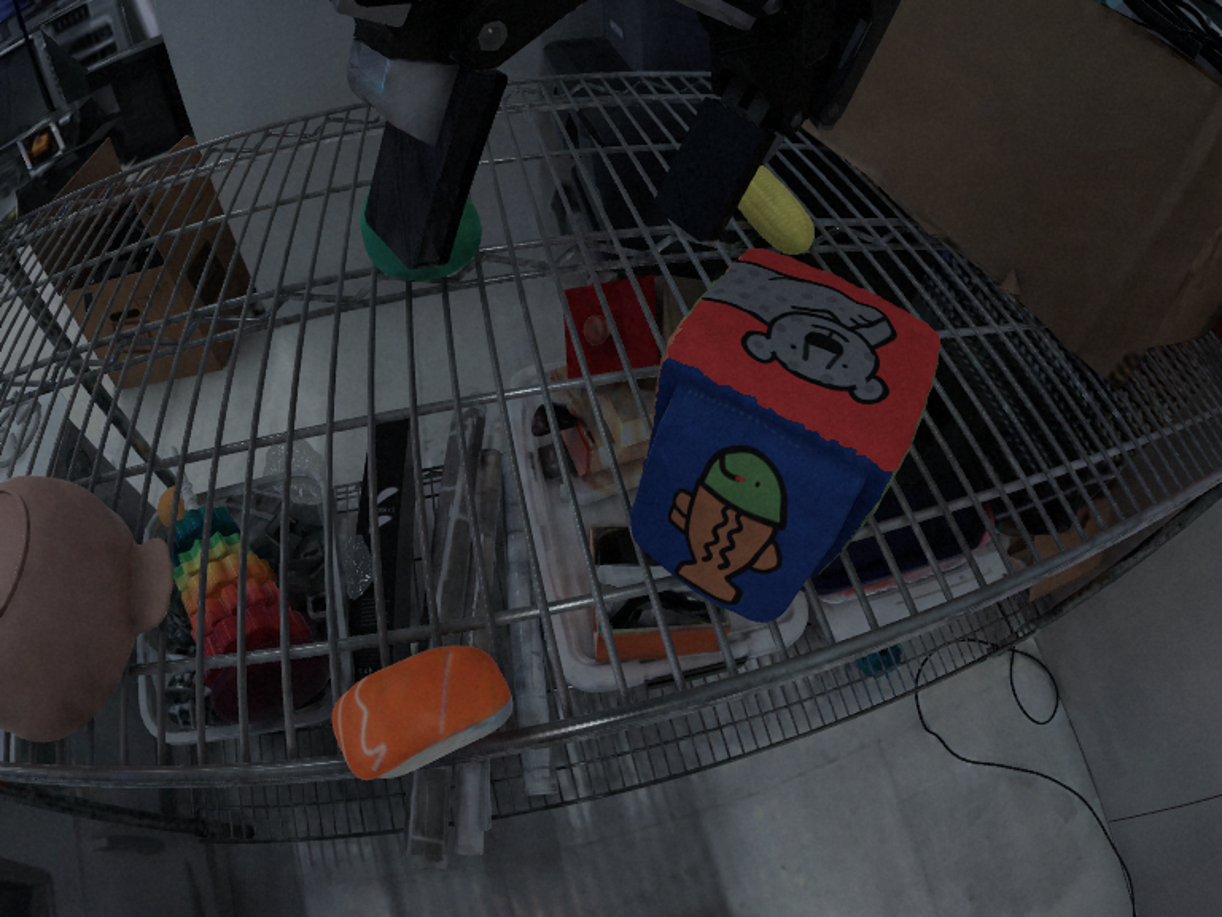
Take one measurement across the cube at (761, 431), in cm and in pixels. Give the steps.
Actual span ≈ 7.7 cm
Edges: (657, 379), (884, 493)
Span in pixels = √((884 − 657)² + (493 − 379)²) = 254 px
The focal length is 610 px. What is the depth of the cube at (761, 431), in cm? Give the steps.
Depth = focal length × actual span / span in pixels = 610 × 7.7 / 254 = 18.5 cm
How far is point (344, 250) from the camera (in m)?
0.33
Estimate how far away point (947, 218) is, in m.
0.35
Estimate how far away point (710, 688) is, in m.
0.20
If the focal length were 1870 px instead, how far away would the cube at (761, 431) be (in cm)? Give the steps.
Depth = focal length × actual span / span in pixels = 1870 × 7.7 / 254 = 56.7 cm
